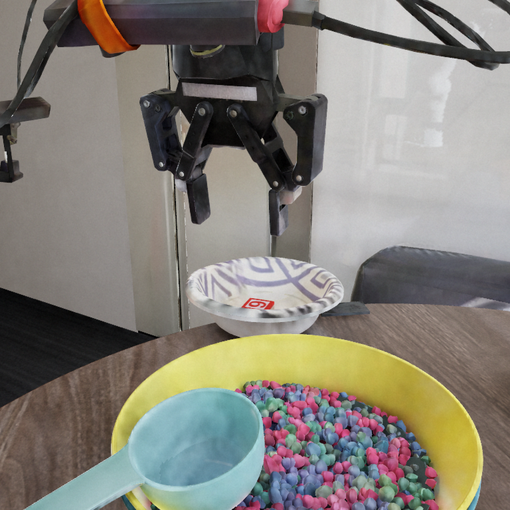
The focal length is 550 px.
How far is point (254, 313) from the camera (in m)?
0.461
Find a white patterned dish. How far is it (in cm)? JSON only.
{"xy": [315, 291], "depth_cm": 55.4}
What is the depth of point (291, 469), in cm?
27.5
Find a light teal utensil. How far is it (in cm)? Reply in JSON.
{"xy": [175, 435], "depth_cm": 27.0}
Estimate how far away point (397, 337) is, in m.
0.512
